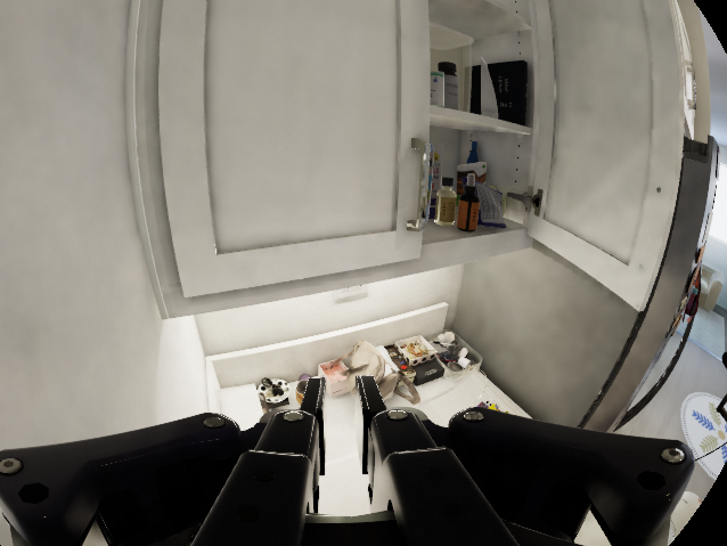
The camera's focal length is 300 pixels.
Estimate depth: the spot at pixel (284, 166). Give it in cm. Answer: 36.9 cm
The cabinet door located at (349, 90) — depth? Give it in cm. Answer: 36.3 cm
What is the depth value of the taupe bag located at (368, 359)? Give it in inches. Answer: 32.6 in
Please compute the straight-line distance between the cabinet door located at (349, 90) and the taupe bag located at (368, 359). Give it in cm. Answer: 67.7 cm
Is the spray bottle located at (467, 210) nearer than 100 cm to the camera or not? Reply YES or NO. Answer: YES
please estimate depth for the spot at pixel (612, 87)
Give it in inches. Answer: 13.6 in
